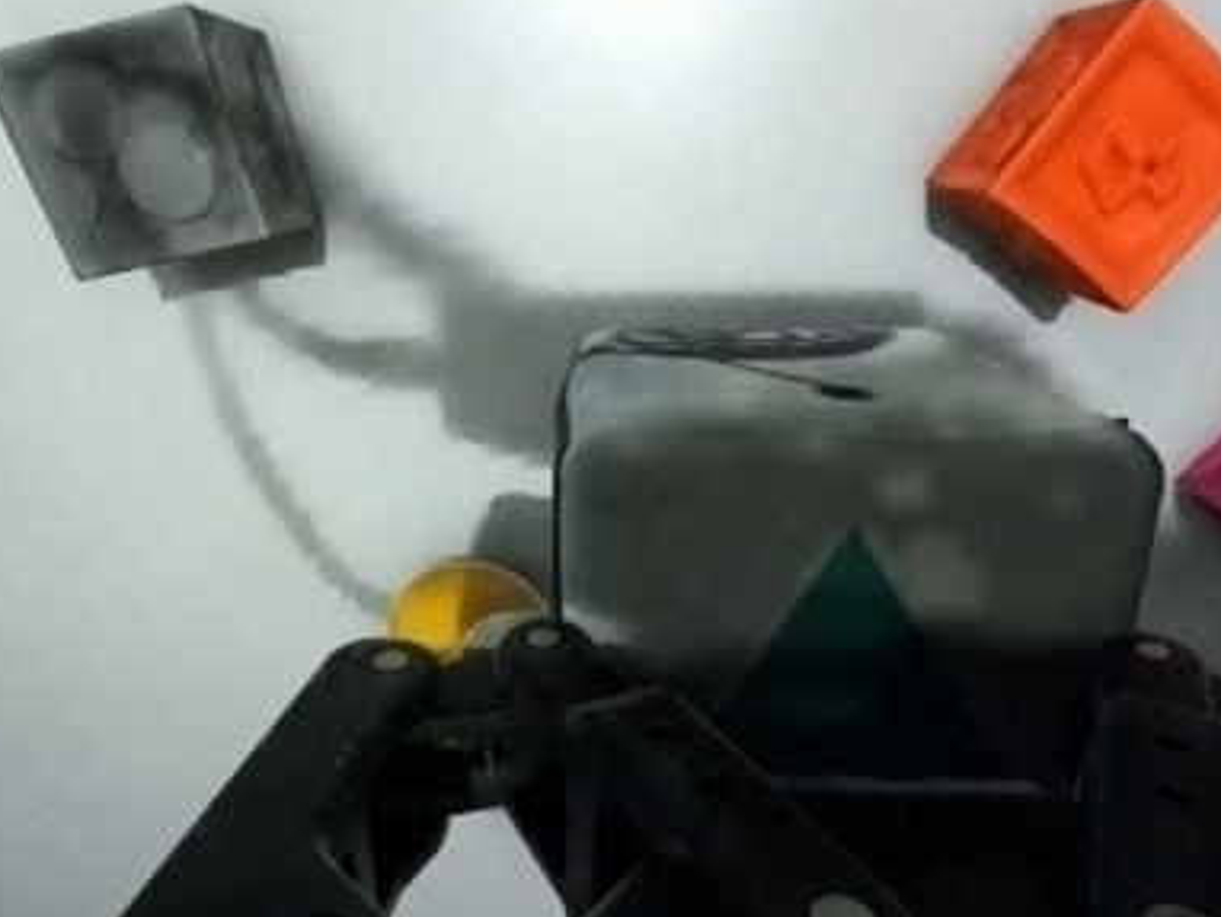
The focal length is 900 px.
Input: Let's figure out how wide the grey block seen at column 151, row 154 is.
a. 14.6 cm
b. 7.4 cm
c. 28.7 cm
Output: b
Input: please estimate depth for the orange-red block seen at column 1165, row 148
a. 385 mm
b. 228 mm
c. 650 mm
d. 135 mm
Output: b
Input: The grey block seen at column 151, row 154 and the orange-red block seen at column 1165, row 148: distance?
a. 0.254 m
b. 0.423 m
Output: a
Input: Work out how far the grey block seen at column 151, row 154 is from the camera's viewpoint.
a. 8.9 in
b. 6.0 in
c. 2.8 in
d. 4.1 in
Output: a
